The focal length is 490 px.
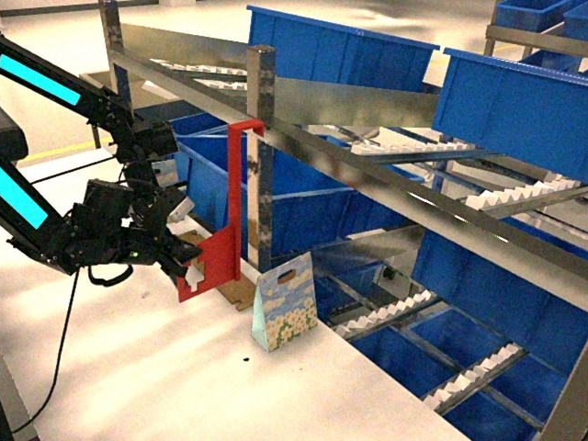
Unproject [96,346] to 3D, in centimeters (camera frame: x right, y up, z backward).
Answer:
(-36.0, -22.9, -87.6)

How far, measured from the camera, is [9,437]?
0.581 metres

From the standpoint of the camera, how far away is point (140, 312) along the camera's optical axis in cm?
95.4

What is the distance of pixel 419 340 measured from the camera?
112.5cm

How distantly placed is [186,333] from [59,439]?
0.878 feet

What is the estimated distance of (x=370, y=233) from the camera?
262.1cm

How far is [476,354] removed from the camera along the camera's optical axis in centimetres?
164.9

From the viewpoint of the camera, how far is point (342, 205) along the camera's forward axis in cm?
136.6

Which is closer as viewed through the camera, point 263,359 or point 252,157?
point 263,359

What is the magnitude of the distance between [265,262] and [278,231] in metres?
0.161

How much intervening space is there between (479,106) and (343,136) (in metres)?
1.594

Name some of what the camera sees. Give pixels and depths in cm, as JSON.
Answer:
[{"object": "red flat bracket", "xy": [214, 247], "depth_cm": 83.7}, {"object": "flower gift bag", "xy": [273, 310], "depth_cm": 85.4}]

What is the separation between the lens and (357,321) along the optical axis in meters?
1.088

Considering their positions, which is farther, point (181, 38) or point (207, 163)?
point (181, 38)

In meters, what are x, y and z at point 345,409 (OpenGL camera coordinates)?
(0.083, -0.303, -0.782)

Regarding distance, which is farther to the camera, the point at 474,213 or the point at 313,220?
the point at 313,220

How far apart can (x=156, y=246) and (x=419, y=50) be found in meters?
0.987

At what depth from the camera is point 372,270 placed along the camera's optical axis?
6.222ft
